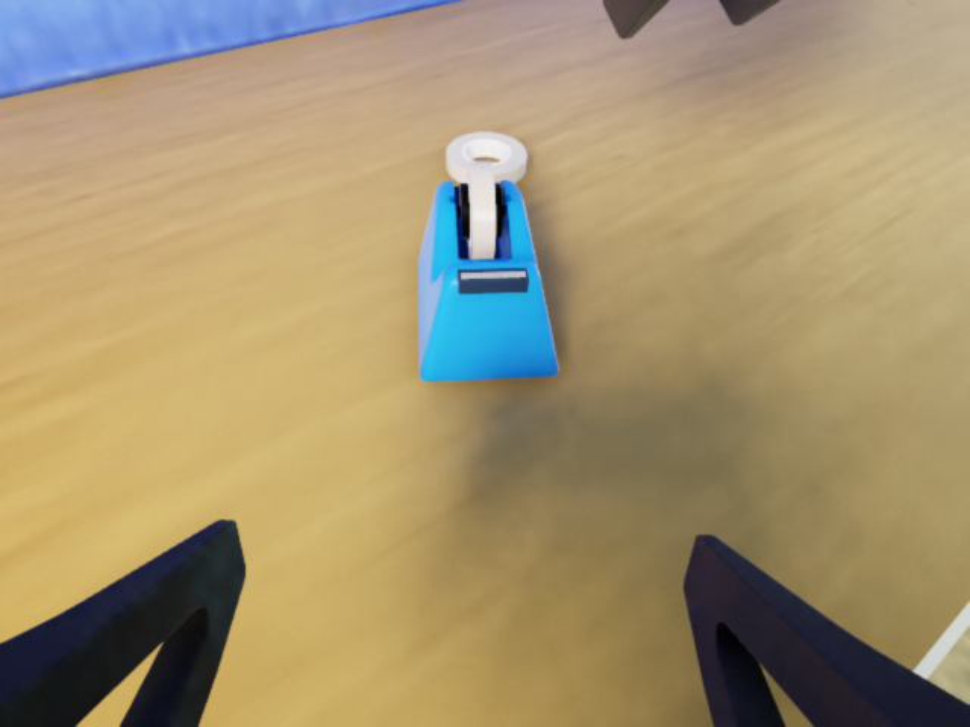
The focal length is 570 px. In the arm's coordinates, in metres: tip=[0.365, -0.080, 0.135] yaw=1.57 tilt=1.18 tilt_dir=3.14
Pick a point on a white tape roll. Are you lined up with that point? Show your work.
White tape roll: pixel (484, 199)
Going straight down, the gripper lands at: (464, 664)
Gap right in the image ~ 0.001 m
Gap up in the image ~ 0.164 m
Image right, in the arm's axes = (cos(yaw), sin(yaw)) = (cos(1.57), sin(1.57)) = (0.001, 1.000)
Image up, in the arm's axes = (-sin(yaw), cos(yaw)) = (-1.000, 0.001)
Move = gap right * image right + gap up * image up = 0.001 * (0.001, 1.000) + 0.164 * (-1.000, 0.001) = (-0.164, 0.001) m
Target = tip + move = (0.365, -0.080) + (-0.164, 0.001) = (0.201, -0.079) m
Distance to move = sqrt((-0.164)**2 + 0.001**2) = 0.164 m
Lined up (within 0.02 m)? 0.164 >= 0.02, so no
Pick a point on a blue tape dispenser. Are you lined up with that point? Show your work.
Blue tape dispenser: pixel (496, 303)
Going straight down, the gripper lands at: (464, 664)
Gap right in the image ~ 0.007 m
Gap up in the image ~ 0.117 m
Image right, in the arm's axes = (cos(yaw), sin(yaw)) = (cos(1.57), sin(1.57)) = (0.001, 1.000)
Image up, in the arm's axes = (-sin(yaw), cos(yaw)) = (-1.000, 0.001)
Move = gap right * image right + gap up * image up = 0.007 * (0.001, 1.000) + 0.117 * (-1.000, 0.001) = (-0.117, 0.007) m
Target = tip + move = (0.365, -0.080) + (-0.117, 0.007) = (0.248, -0.073) m
Distance to move = sqrt((-0.117)**2 + 0.007**2) = 0.117 m
Lined up (within 0.02 m)? 0.117 >= 0.02, so no
